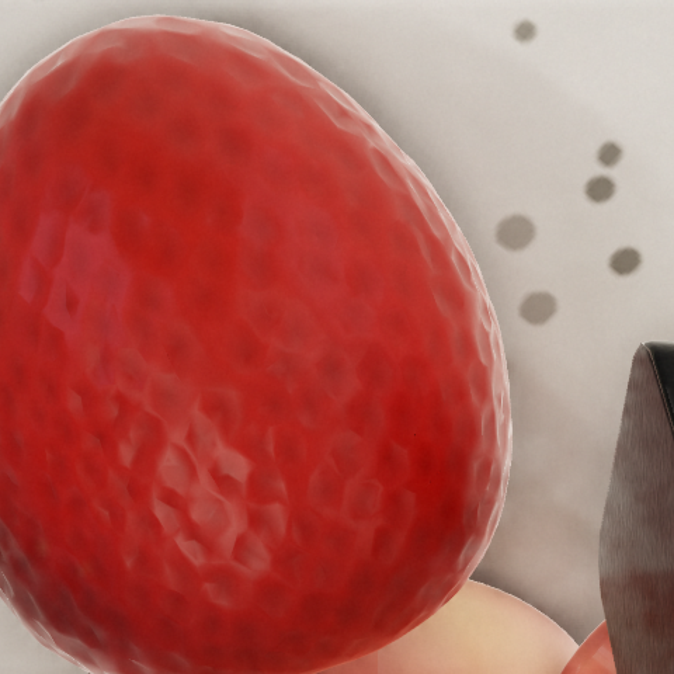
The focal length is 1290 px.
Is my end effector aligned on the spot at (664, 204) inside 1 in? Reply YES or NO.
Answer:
NO
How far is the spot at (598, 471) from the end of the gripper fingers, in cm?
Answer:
4.8 cm
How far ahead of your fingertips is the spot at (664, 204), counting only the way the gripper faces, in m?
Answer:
0.021 m
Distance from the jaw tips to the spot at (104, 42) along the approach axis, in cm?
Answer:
0.8 cm
